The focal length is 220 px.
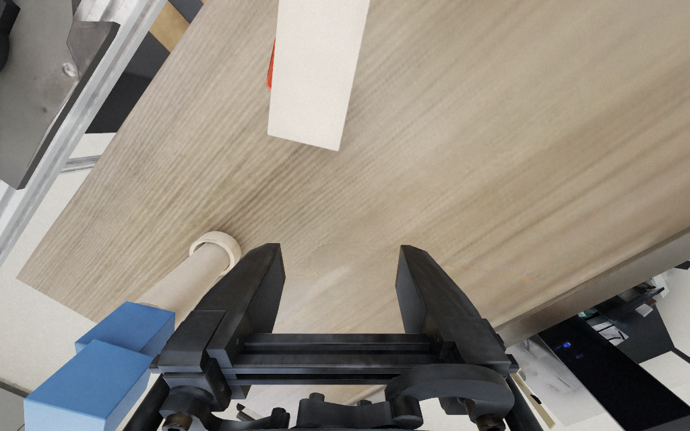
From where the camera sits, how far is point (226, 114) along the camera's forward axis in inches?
6.98

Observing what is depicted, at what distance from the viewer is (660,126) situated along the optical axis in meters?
0.180

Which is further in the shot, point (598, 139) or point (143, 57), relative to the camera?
point (143, 57)

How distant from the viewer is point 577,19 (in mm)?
154

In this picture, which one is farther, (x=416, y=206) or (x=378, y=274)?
(x=378, y=274)

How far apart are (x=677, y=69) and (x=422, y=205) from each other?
0.683 feet

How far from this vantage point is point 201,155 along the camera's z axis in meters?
0.190

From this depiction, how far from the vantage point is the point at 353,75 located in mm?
81

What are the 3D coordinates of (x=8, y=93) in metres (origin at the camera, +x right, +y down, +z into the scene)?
(-0.260, -0.095, 0.169)

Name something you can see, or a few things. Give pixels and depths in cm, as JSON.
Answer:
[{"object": "white arch block", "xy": [329, 68], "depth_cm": 8.0}, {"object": "tall cream cylinder", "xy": [210, 259], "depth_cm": 19.0}]

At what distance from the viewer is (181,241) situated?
0.729 ft

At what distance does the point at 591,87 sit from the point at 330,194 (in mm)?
221

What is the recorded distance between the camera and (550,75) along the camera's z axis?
0.546 feet

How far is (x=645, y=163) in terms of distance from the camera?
19.1 cm

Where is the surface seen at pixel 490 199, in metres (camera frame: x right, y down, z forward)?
(0.135, -0.015, 0.204)

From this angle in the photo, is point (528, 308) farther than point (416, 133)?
Yes

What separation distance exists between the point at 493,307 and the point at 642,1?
27.6 cm

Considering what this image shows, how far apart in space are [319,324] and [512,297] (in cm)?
22.5
